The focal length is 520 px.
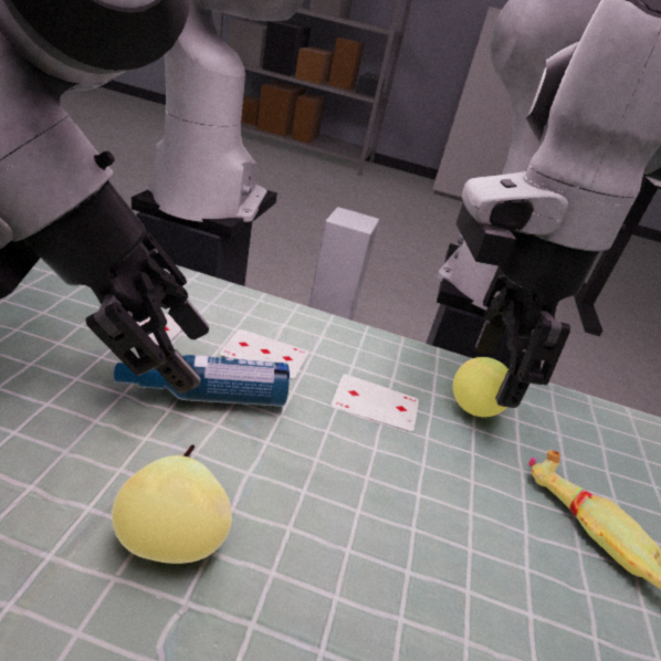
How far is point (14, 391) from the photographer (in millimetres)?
456

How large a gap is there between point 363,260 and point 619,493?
1.725ft

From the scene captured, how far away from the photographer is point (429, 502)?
1.454ft

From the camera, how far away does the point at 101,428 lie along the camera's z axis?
44.1 cm

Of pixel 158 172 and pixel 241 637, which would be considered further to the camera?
pixel 158 172

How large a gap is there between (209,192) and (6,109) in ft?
1.554

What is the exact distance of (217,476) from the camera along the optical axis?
0.422 meters

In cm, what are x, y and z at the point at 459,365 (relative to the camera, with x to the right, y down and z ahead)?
(15.8, 4.3, 63.2)

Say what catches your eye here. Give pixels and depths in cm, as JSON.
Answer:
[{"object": "yellow rubber chicken", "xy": [602, 527], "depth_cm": 42.6}, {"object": "flat rectangle", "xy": [365, 401], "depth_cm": 53.3}, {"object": "yellow pear", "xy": [174, 524], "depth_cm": 31.7}]

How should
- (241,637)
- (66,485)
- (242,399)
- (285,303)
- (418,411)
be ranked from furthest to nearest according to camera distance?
(285,303), (418,411), (242,399), (66,485), (241,637)

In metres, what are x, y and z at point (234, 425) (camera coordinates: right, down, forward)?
(-0.088, 0.087, 0.474)

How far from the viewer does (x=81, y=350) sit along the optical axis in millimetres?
518

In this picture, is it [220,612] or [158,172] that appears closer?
[220,612]

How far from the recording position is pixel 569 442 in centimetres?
54.9

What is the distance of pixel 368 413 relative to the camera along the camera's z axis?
1.707ft

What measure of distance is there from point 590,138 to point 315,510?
0.352m

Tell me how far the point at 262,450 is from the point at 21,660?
21.7 centimetres

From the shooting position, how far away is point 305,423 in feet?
1.620
